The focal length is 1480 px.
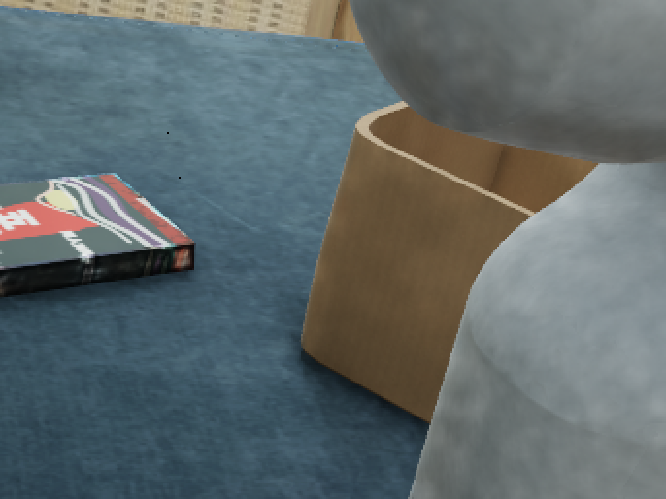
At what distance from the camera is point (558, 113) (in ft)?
1.02

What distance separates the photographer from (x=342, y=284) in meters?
0.79

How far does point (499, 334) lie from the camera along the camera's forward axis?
16.17 inches

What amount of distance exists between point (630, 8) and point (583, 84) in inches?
0.75

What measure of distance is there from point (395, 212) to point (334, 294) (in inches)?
2.47

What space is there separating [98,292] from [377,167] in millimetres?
187

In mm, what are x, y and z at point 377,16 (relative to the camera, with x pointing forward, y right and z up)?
(323, 10, 51)

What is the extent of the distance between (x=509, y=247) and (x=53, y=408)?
0.36m

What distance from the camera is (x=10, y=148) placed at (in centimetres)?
97.5

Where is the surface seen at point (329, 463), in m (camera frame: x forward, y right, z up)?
(0.739, -0.002, -0.106)

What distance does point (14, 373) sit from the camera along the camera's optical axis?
0.75m

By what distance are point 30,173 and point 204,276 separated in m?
0.15

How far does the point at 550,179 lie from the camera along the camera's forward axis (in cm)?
95.0

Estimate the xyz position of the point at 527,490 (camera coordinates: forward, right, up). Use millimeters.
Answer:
(406, 53, -66)

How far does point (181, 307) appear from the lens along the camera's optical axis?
842 mm

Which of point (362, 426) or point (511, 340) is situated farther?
point (362, 426)

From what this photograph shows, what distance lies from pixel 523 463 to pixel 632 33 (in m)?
0.15

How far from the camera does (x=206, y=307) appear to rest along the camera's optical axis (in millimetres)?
848

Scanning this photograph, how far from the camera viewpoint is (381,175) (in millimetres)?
757
